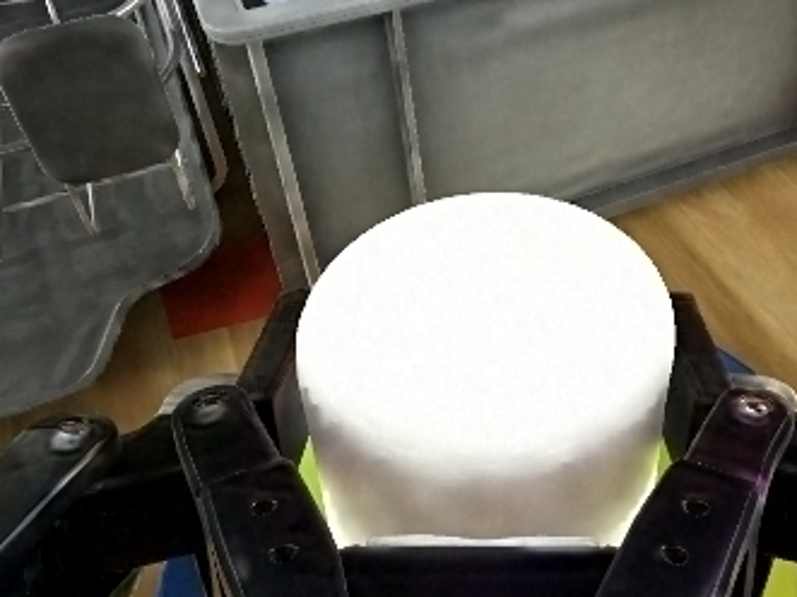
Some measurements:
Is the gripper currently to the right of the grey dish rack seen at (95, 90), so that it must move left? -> Yes.
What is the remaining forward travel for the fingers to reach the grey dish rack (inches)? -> 3.3
